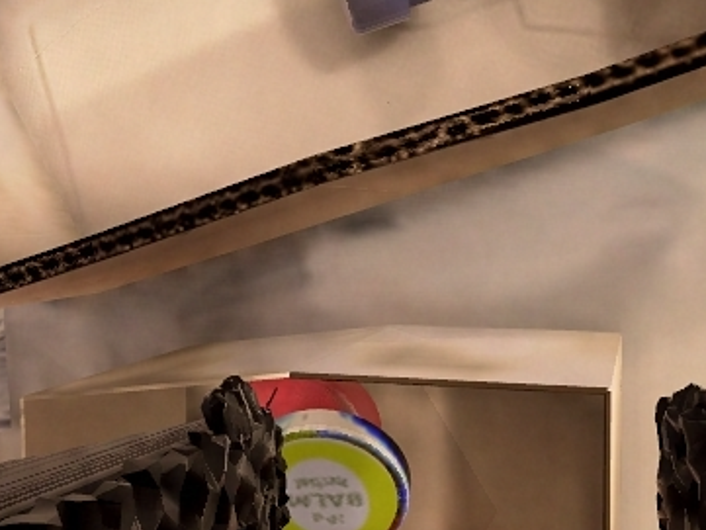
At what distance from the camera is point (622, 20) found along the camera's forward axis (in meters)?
0.178

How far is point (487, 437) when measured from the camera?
0.193 meters

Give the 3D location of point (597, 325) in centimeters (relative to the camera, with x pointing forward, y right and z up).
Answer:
(18.7, 5.4, -1.3)

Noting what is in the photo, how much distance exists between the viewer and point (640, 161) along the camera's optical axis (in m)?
0.182

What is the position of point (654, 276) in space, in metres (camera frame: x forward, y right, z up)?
(0.183, 0.065, -0.003)

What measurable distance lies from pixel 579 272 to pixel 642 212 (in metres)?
0.019

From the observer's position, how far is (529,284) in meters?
0.192

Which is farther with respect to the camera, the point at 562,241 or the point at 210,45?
the point at 210,45

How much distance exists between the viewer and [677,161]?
179mm

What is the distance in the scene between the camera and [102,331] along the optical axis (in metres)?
0.230

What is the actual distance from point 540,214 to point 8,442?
159 millimetres

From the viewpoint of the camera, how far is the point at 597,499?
0.185m

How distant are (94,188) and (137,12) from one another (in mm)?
46

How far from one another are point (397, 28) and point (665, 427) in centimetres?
13.9

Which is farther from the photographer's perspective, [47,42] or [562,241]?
[47,42]

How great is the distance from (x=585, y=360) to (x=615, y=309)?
0.128 feet

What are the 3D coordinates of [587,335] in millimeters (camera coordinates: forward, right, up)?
(181, 50, -15)

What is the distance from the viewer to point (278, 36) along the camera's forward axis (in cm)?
20.4

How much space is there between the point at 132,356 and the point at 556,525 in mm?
115

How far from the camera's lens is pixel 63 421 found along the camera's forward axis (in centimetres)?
17.3
